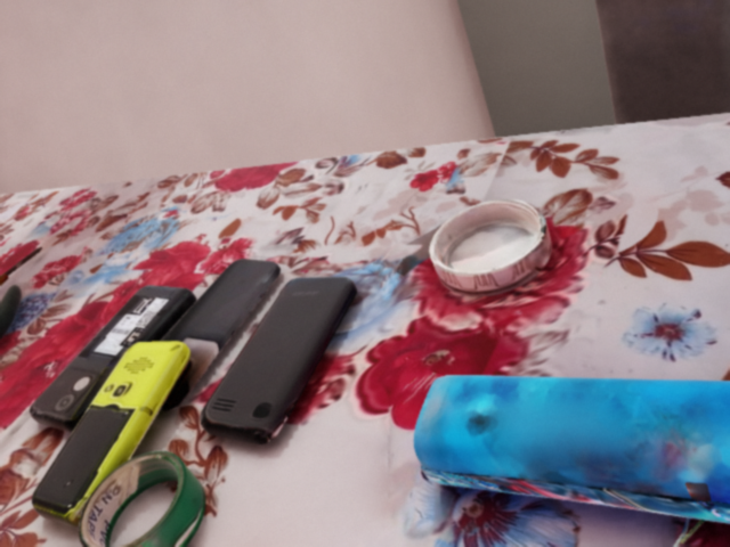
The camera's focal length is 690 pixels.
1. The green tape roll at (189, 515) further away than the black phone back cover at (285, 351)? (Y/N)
N.
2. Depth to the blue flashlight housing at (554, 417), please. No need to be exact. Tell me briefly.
Maybe 23 centimetres.
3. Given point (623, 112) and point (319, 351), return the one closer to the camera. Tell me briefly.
Point (319, 351) is nearer.
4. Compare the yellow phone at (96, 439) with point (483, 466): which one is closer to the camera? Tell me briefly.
It's point (483, 466).
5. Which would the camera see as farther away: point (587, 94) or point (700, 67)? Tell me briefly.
Point (587, 94), by depth.
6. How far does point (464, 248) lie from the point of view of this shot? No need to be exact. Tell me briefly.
I'd estimate 37 centimetres.
